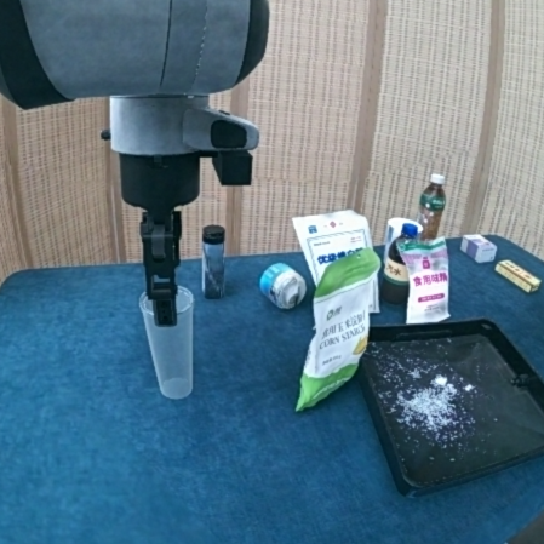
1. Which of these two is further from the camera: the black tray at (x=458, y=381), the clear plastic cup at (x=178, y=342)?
the black tray
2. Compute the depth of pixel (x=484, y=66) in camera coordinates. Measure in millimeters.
1001 millimetres
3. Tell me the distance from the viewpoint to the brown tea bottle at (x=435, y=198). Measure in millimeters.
728 millimetres
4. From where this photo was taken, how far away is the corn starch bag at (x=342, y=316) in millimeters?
420 millimetres
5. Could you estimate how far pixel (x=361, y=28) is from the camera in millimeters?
1116 millimetres
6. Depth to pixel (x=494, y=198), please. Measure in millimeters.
1143 millimetres
